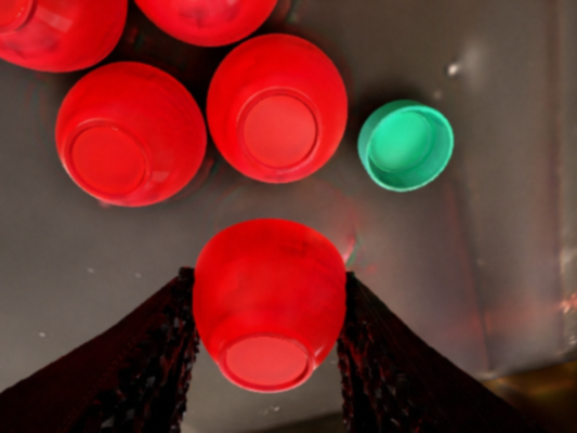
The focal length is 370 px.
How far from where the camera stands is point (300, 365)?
0.081 m

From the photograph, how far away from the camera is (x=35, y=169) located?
11.6 cm

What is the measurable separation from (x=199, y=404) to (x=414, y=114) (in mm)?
157

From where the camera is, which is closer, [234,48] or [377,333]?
[377,333]

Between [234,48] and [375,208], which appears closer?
[234,48]

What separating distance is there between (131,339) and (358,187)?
87 mm

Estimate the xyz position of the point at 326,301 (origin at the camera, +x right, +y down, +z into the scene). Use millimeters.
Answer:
(8, 19, 82)

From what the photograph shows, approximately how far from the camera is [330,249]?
9.2 cm

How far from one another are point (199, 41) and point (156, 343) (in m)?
0.072

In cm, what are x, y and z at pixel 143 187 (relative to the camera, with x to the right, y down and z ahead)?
(-3.7, -0.7, 9.4)

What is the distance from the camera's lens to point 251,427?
0.185 metres

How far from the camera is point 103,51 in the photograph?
0.097 meters

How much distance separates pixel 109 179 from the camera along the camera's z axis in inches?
3.66

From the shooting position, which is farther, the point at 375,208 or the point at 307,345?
the point at 375,208

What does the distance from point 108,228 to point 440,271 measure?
0.405ft

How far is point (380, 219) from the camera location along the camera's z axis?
13.2cm

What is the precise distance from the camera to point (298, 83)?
0.285 ft
